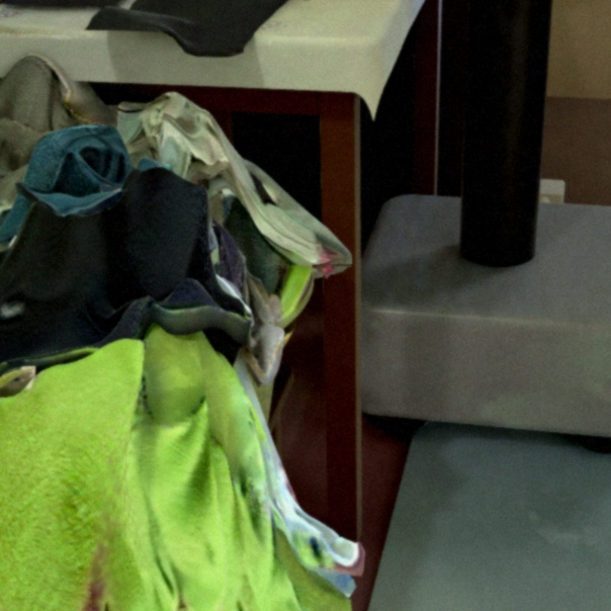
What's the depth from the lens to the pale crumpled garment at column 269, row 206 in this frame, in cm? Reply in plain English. Roughly 161 cm from the viewpoint.
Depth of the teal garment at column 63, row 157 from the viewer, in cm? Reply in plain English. 144 cm, roughly.
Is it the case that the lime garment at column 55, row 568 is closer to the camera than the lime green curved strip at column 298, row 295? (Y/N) Y
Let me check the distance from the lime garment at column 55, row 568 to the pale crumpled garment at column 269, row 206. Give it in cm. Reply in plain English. I'd say 65 cm.
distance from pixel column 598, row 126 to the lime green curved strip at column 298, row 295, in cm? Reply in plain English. Just about 223 cm.
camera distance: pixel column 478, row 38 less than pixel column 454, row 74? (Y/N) Y
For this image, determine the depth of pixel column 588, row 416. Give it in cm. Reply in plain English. Pixel column 588, row 416 sits about 210 cm away.
